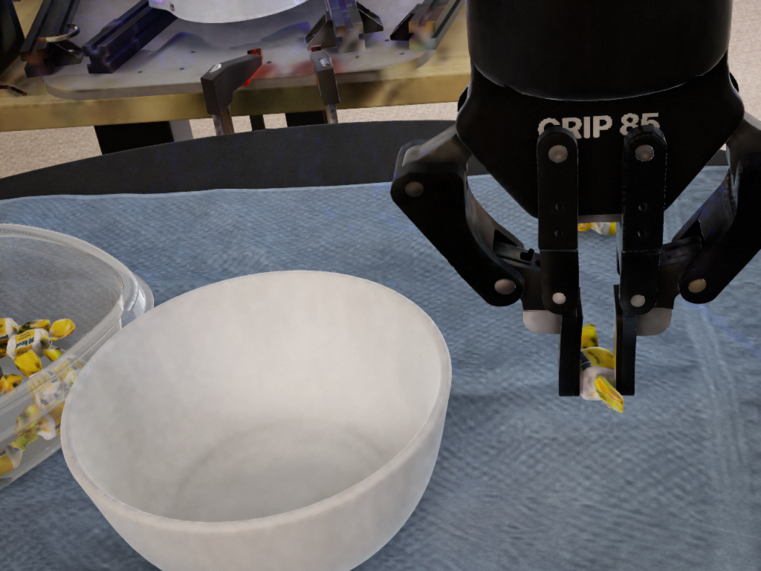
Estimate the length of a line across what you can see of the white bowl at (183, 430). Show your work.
Physical size ≈ 15.5 cm
Edges: (60, 420), (445, 420)
Apparent size = 445 − 60 = 385 px
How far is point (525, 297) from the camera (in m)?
0.359
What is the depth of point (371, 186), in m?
0.707
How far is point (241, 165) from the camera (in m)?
0.762
